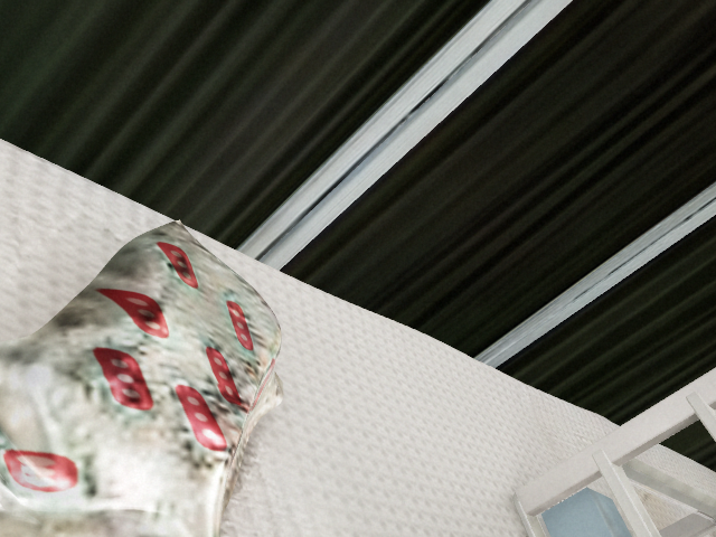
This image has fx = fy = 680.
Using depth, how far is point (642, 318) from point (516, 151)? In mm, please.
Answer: 431
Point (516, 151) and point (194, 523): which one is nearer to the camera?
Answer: point (194, 523)
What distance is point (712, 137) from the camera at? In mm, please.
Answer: 885
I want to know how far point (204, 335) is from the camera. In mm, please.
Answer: 230
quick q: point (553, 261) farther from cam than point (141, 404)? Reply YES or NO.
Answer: YES
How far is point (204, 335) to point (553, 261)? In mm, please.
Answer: 821
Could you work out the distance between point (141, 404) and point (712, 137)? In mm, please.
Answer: 890
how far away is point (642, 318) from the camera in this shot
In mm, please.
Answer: 1083
